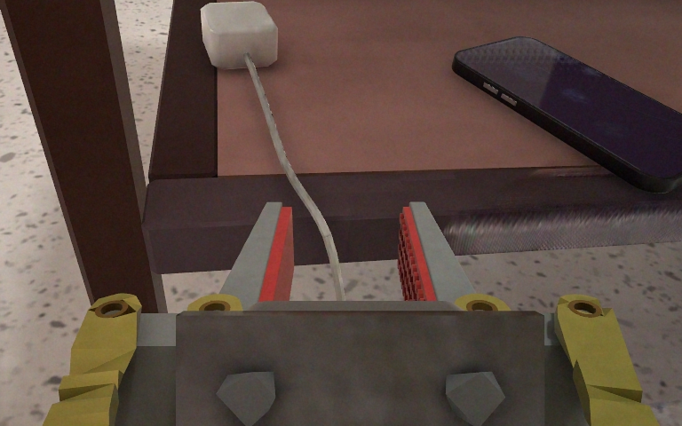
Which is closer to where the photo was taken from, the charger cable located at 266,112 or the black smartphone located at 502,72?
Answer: the charger cable
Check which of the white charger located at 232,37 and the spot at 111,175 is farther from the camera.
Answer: the white charger located at 232,37
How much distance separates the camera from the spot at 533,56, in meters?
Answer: approx. 0.353 meters
